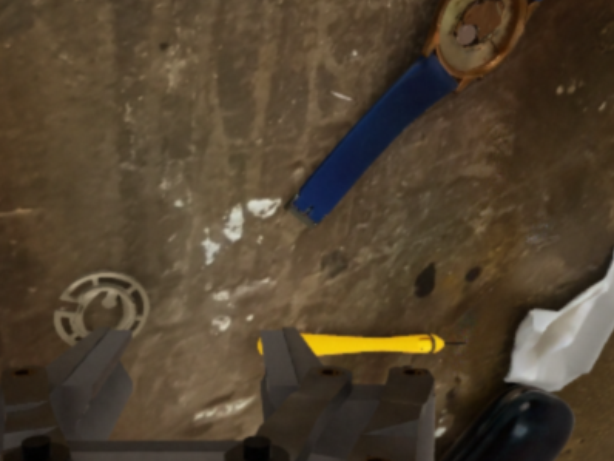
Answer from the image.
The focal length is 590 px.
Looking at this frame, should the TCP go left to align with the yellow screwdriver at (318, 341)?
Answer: No.
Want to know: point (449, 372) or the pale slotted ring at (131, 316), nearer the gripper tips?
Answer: The pale slotted ring at (131, 316).
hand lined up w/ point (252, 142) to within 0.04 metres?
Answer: No.
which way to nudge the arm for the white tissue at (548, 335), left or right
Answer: Right.
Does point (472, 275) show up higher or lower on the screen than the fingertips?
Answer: Higher.
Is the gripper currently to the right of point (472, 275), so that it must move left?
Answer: No.
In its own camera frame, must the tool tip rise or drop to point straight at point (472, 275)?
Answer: Up.
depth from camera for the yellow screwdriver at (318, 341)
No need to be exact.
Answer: Approximately 0.26 metres.
